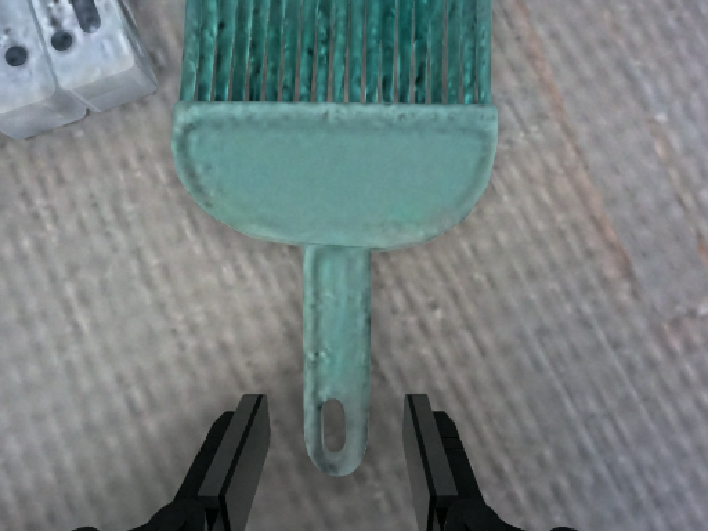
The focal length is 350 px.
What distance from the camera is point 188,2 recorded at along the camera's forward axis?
0.447ft

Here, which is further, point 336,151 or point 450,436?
point 336,151

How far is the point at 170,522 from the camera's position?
73 mm

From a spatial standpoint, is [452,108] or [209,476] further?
[452,108]

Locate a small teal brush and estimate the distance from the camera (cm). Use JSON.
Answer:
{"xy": [404, 166], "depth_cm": 12.9}

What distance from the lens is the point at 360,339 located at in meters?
0.124

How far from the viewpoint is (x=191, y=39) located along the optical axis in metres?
0.136

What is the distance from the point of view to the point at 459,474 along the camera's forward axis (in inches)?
3.54

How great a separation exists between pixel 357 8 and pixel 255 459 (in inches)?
6.44

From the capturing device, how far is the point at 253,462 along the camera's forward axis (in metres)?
0.102

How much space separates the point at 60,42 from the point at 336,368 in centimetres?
15.4

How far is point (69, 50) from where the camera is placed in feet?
0.416

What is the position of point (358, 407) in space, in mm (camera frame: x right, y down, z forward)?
(2, 49, 122)

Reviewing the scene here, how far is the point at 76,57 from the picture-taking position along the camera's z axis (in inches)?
4.98

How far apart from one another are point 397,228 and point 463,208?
0.99 inches

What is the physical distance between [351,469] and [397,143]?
0.384 ft

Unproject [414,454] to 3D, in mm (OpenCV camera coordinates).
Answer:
(17, 54, 100)
